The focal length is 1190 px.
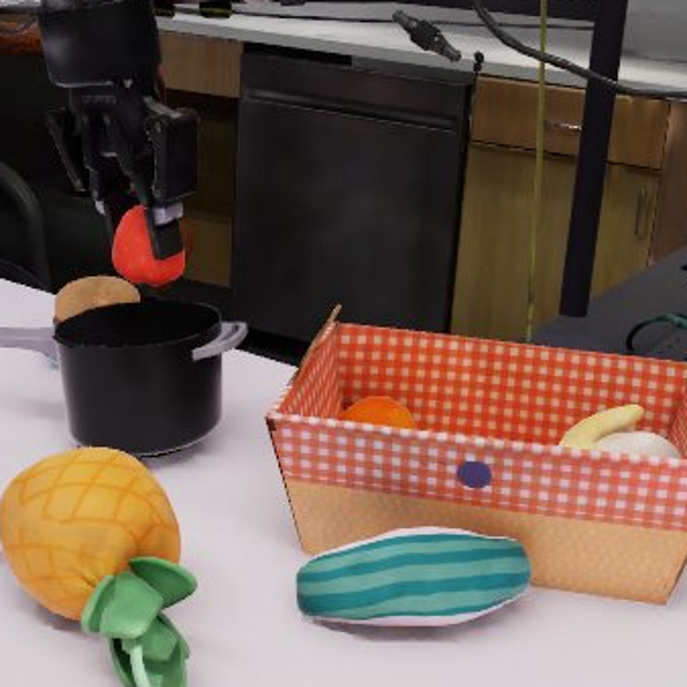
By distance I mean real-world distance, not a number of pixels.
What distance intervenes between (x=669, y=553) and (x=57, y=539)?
33.6 centimetres

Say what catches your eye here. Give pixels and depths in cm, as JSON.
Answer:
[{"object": "watermelon slice toy", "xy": [454, 564], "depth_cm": 64.9}, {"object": "red toy", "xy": [147, 273], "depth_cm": 82.0}, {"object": "black saucepan", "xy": [157, 405], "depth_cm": 81.3}, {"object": "orange pineapple toy", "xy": [127, 545], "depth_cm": 62.6}]

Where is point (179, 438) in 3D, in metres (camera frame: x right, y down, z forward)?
(-0.110, 0.063, 0.827)

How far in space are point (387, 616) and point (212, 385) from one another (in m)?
0.255

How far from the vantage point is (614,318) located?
4.460 ft

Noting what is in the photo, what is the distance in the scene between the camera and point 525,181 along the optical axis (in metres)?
2.703

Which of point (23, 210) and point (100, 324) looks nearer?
point (100, 324)

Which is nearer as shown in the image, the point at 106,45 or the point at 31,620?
the point at 31,620

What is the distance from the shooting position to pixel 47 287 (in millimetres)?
2082

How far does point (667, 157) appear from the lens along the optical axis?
2542 millimetres

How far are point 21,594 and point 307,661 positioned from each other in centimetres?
16.7

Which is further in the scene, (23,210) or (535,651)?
(23,210)

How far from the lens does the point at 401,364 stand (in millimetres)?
838

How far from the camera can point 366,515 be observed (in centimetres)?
71.0

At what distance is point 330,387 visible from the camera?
0.817 meters

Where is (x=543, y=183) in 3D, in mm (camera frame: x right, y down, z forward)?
(458, -365, 2684)

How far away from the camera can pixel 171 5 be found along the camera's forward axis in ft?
2.762

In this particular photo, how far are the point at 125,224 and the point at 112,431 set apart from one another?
0.140 metres
